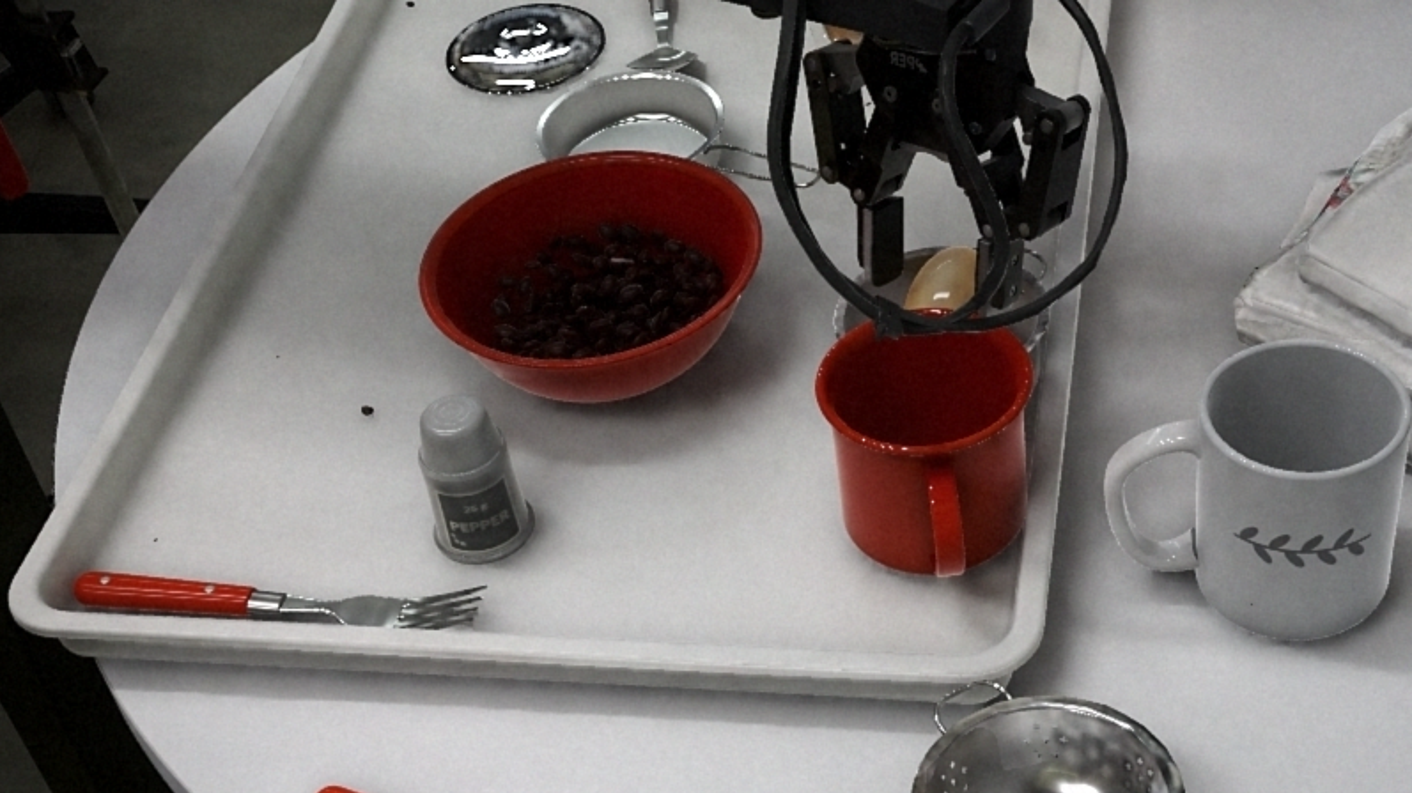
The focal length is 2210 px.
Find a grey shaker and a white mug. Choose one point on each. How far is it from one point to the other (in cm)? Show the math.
Grey shaker: at (461, 496), depth ≈ 95.4 cm
White mug: at (1287, 498), depth ≈ 84.8 cm
Offset across the image ≈ 33.4 cm
Depth offset = 95.4 − 84.8 = 10.6 cm
Distance = √(offset across the image² + depth offset²) = √(33.4² + 10.6²) = 35.0 cm
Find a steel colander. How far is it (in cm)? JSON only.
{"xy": [1010, 779], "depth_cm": 85.4}
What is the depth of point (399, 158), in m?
1.208
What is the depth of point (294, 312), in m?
1.122
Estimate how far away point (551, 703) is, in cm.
92.6
